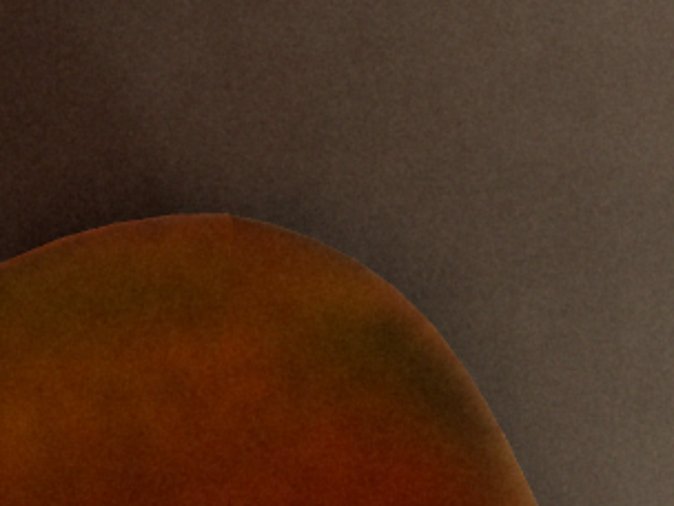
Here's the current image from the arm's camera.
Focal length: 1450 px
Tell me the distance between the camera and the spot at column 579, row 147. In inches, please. 4
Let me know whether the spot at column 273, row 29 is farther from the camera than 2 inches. Yes
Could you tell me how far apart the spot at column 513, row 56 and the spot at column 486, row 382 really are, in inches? 1
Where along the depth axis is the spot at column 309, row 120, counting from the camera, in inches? 4
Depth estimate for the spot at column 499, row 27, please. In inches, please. 4
